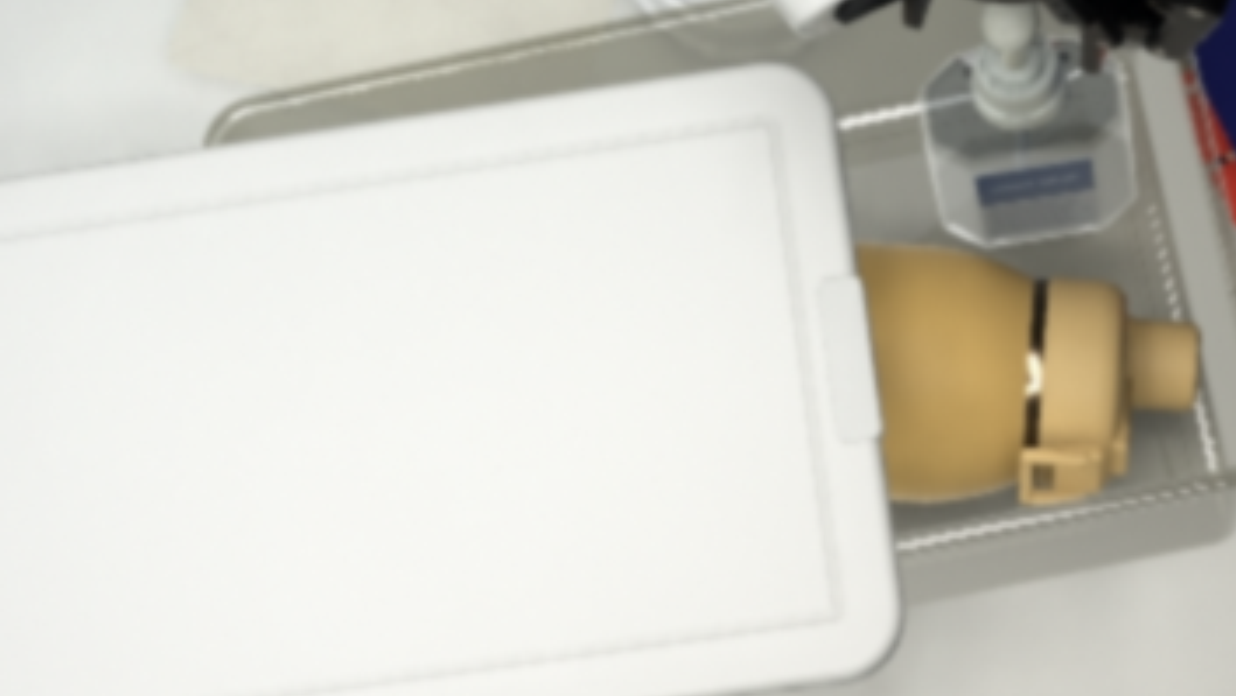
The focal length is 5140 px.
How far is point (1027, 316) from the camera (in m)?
1.69
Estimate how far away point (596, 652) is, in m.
1.63
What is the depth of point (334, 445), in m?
1.65
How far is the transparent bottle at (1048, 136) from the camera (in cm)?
168.0
